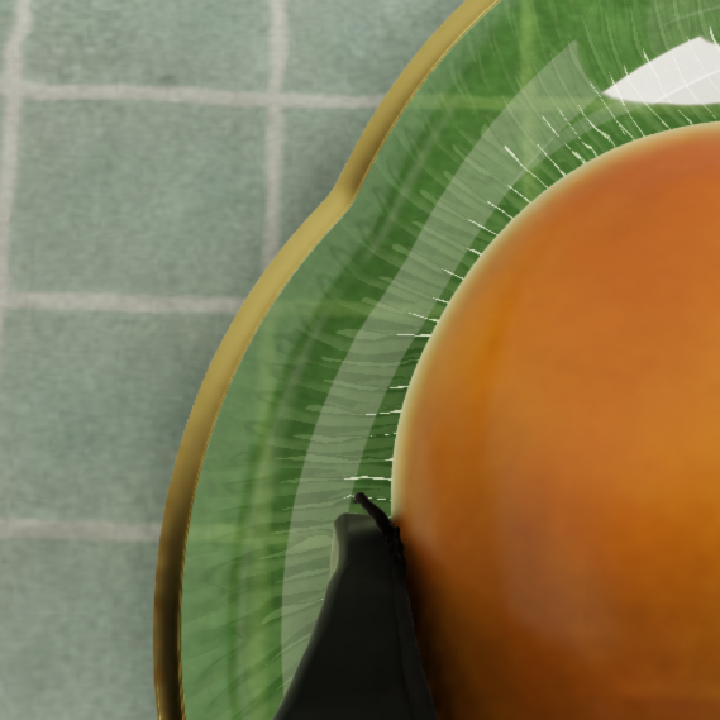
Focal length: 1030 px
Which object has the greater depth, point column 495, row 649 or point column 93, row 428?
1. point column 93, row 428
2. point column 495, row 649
1

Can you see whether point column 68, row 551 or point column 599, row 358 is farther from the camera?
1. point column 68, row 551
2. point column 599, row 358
1

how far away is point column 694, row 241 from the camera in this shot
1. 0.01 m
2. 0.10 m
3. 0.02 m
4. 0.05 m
2

